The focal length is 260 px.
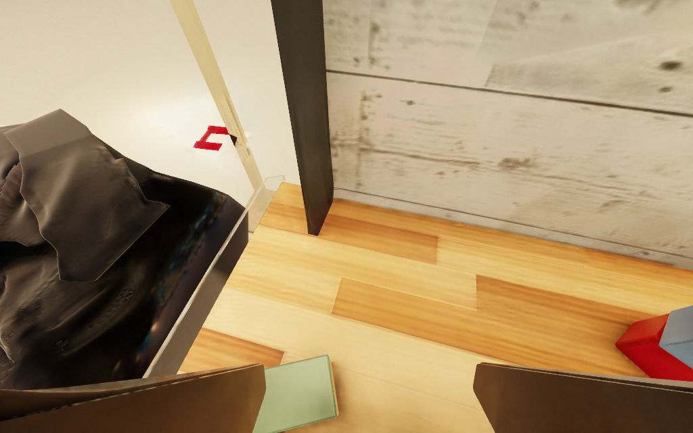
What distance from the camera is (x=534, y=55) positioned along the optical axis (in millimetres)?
123

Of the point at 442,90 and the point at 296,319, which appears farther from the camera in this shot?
the point at 296,319

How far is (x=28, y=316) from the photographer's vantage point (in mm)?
188

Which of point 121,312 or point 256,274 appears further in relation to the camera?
point 121,312

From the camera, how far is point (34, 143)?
297mm

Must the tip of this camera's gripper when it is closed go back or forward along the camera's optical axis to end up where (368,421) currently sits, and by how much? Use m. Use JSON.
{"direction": "forward", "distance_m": 0.064}

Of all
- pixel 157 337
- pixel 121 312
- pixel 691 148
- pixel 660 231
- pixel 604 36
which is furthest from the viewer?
pixel 157 337

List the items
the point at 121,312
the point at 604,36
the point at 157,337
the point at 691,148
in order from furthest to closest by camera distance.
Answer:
the point at 157,337 > the point at 121,312 > the point at 691,148 > the point at 604,36

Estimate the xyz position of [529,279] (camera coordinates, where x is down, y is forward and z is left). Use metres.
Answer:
(0.050, 0.205, -0.146)

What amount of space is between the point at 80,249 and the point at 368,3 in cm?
26.2

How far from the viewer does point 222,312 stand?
0.631 feet

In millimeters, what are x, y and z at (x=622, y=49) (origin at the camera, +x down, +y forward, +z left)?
(-73, 113, -121)

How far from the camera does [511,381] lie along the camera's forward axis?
71 mm

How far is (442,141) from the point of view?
6.78 inches

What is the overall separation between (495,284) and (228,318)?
0.675 feet

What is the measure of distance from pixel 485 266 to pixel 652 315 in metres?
0.12

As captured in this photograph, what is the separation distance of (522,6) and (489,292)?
0.18 meters

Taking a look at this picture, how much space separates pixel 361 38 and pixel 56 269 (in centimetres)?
29.0

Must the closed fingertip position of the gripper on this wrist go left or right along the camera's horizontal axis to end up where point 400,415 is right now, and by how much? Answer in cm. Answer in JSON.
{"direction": "right", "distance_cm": 2.5}

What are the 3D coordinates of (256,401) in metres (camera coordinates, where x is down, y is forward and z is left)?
(0.059, 0.082, 0.029)

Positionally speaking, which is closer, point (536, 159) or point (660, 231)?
point (536, 159)

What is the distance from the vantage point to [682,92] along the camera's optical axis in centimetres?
12.0

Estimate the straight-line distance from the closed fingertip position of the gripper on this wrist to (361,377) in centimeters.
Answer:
9.2

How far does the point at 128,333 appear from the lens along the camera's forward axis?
0.28 metres

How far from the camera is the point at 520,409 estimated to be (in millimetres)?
68

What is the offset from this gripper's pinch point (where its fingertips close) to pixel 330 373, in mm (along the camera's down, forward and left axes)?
(32, 53, 17)

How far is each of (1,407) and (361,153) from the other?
7.55 inches
